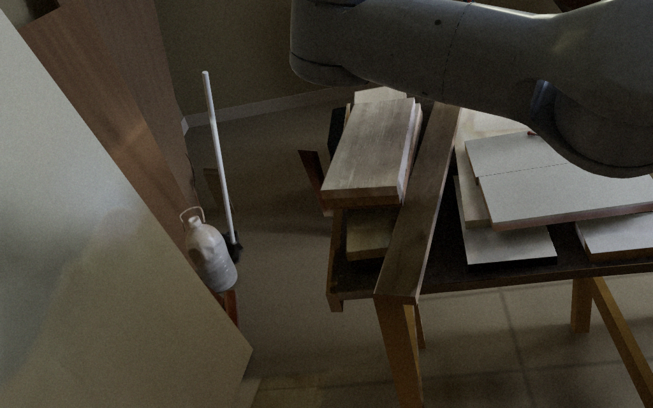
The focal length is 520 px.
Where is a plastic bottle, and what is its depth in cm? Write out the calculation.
Location: (205, 257)
Edge pixels: (189, 217), (229, 288)
Apparent size = sqrt((229 - 189)^2 + (288 - 217)^2) = 81 px
Real size ≈ 35.5 cm
Distance = focal length * real size / apparent size = 520 * 35.5 / 81 = 227.9 cm
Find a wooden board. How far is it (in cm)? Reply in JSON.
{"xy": [354, 171], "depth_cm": 87.7}
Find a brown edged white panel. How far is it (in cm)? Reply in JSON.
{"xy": [534, 156], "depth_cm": 89.1}
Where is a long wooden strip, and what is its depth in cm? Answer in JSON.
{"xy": [439, 148], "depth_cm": 98.2}
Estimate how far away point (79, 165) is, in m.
1.375
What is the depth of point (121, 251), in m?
1.449
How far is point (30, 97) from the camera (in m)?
1.281
